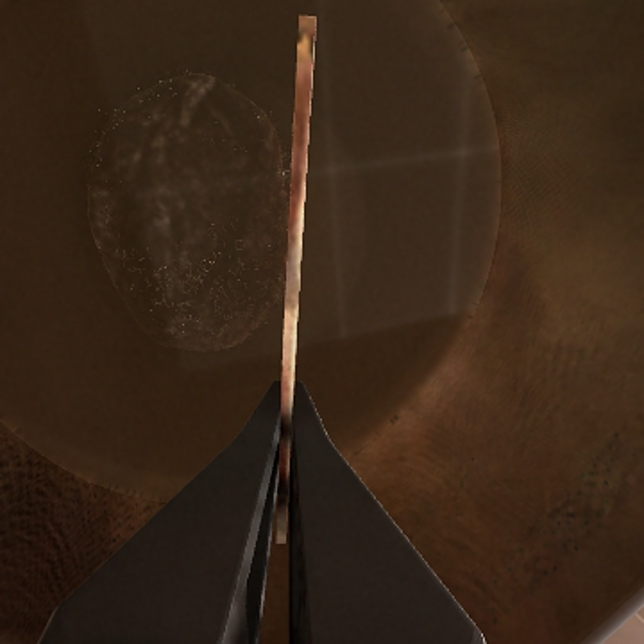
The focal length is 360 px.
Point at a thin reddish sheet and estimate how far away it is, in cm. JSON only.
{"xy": [301, 135], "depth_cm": 6.7}
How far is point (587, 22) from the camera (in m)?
0.09
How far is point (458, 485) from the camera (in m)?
0.12
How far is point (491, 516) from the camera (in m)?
0.11
